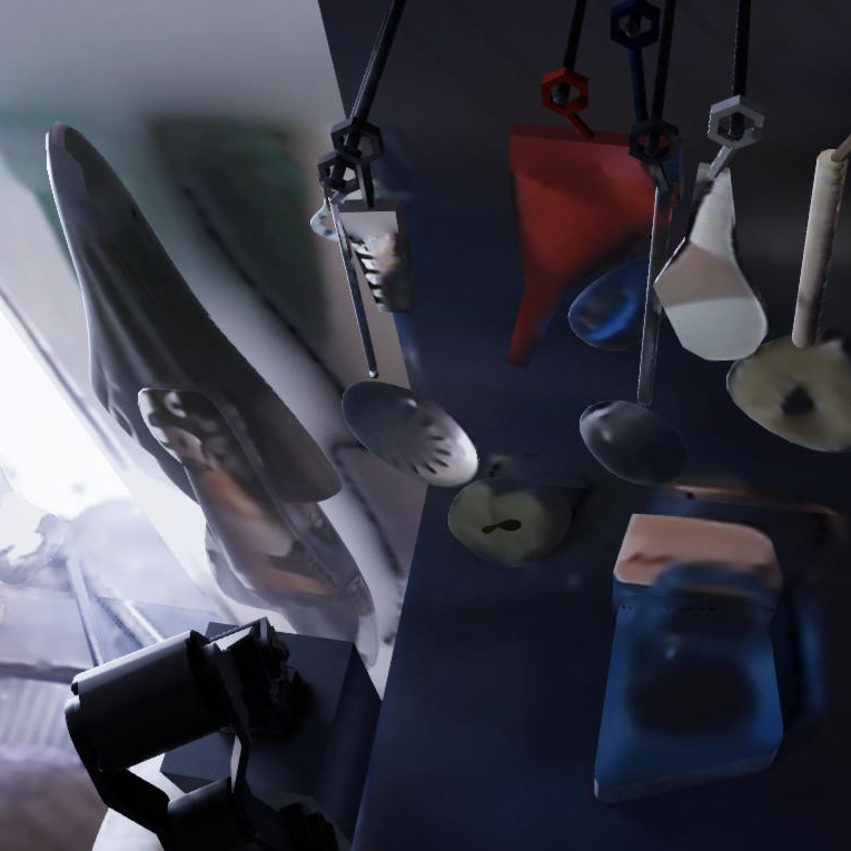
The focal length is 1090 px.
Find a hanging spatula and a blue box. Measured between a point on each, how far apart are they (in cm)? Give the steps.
Hanging spatula: pixel (704, 297), depth ≈ 60.4 cm
Blue box: pixel (664, 730), depth ≈ 89.1 cm
Difference in the image plane ≈ 32.2 cm
Depth difference = 89.1 - 60.4 = 28.7 cm
Total distance = sqrt(difference in the image plane^2 + depth difference^2) = sqrt(32.2^2 + 28.7^2) = 43.1 cm
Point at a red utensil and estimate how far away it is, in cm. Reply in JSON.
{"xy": [573, 229], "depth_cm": 64.5}
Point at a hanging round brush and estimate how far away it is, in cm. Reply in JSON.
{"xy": [797, 394], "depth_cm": 66.2}
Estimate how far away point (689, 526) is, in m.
0.942
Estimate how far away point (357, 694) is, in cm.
102.4
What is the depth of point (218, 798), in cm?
61.0
